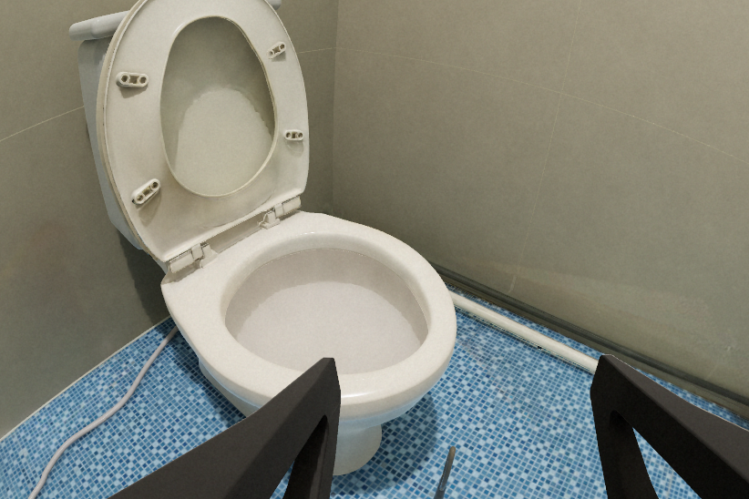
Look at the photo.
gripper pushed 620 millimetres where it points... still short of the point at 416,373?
no
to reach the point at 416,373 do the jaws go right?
no
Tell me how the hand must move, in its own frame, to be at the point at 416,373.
31 millimetres to the left, 271 millimetres down and 290 millimetres forward
